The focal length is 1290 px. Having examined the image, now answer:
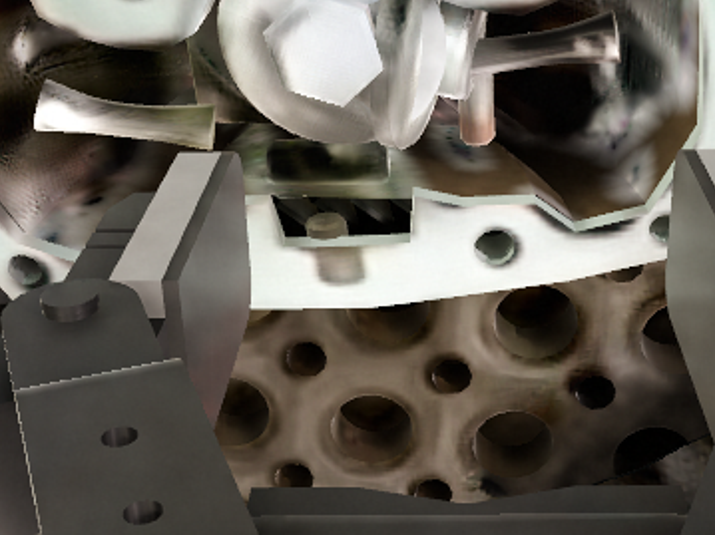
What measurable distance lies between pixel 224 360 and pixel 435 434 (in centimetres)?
17.7

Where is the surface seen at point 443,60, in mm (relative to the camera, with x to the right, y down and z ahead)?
(15, -37, 230)

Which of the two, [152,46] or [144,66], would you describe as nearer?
[152,46]

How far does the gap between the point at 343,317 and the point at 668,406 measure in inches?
3.23

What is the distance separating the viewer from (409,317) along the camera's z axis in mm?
313

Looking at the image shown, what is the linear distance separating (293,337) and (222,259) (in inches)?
6.47

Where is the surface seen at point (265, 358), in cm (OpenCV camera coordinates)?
(-2.2, 2.2, 31.1)

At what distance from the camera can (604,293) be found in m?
0.297

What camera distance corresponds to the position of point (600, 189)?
0.824 feet

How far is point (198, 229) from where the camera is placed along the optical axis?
13.3cm

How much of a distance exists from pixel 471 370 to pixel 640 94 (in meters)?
0.088

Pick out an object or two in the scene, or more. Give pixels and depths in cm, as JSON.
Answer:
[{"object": "hexagonal cap", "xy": [305, 72], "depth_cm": 22.6}]

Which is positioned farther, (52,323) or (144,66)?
(144,66)

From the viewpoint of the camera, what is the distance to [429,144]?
264 mm

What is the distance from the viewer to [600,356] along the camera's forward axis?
1.000 ft

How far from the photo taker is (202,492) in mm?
82

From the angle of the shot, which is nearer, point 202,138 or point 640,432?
point 202,138

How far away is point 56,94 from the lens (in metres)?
0.244
